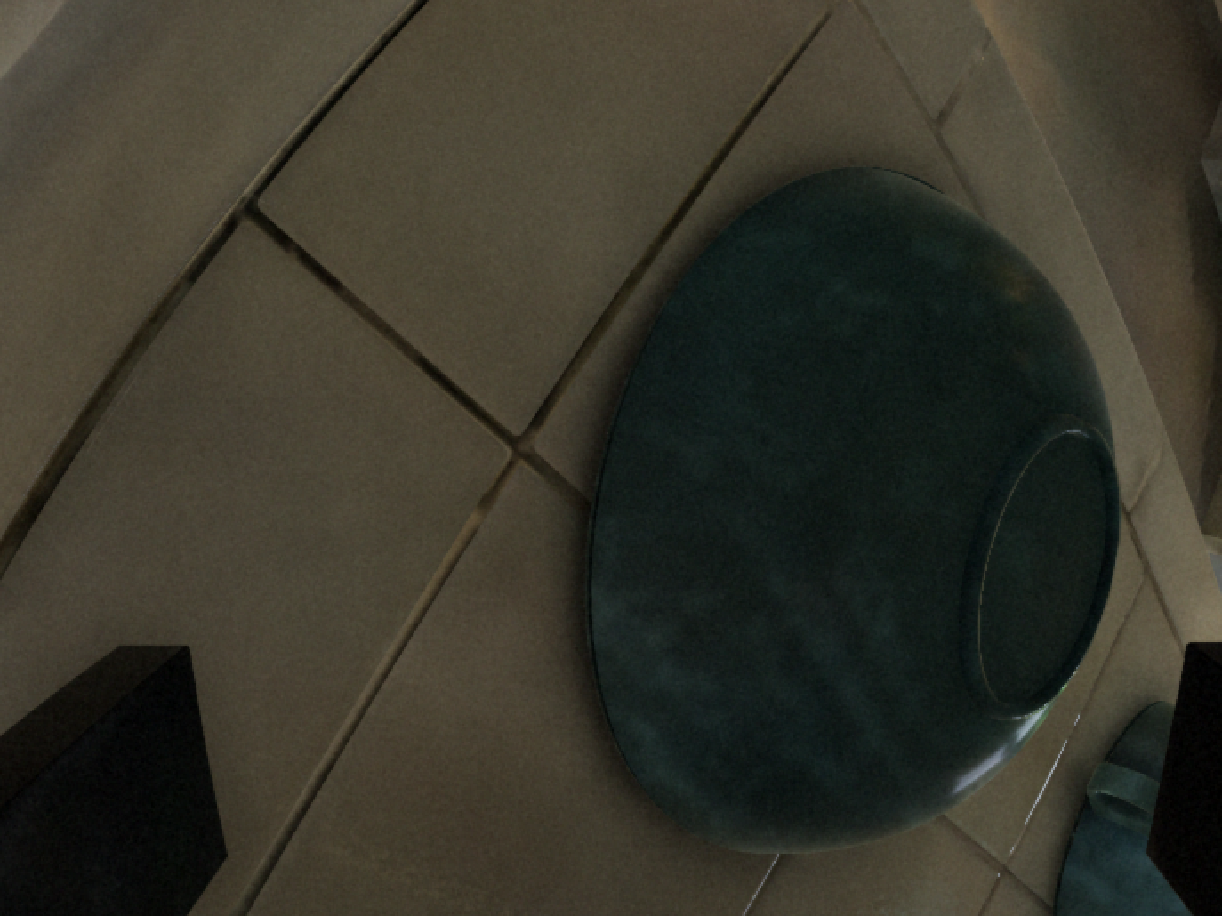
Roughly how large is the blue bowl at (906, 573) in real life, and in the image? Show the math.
True span ≈ 12.7 cm
Edges: (790, 853), (924, 181)
Apparent span = √((924 − 790)² + (853 − 181)²) = 685 px
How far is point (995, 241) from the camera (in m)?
0.19
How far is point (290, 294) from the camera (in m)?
0.13
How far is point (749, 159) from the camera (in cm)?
17.7
